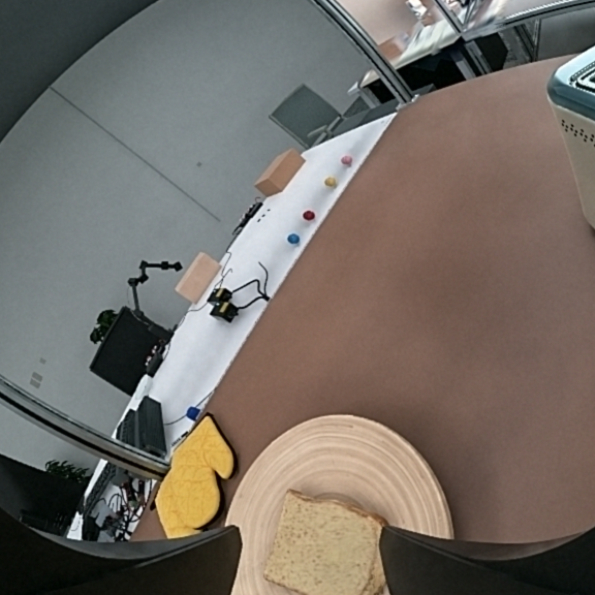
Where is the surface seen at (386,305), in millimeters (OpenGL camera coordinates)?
(126, -11, -448)

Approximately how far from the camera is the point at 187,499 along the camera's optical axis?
0.458 meters

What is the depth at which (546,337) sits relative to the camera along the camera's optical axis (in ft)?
0.818

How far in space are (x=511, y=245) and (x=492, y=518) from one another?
30.5cm

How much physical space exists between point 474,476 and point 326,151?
3.791ft

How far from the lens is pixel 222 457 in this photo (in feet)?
1.601

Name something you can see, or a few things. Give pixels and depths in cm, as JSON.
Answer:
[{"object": "tan block", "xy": [204, 262], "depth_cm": 118.1}, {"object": "yellow oven mitt", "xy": [202, 500], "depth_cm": 44.2}, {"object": "bread slice", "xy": [344, 561], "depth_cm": 22.7}]

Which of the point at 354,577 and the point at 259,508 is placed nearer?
the point at 354,577

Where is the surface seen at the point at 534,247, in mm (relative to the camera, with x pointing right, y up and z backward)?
(276, 62, -309)

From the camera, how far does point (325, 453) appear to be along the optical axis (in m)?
0.339

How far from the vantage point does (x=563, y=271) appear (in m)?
0.266

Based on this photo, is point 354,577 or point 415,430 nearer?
point 354,577

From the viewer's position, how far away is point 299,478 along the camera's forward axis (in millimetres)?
349

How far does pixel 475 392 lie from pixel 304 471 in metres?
0.215

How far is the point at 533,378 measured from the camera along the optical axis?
9.45 inches

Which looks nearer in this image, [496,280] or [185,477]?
[496,280]

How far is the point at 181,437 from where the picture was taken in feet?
2.250

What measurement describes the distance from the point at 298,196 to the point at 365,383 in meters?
0.794
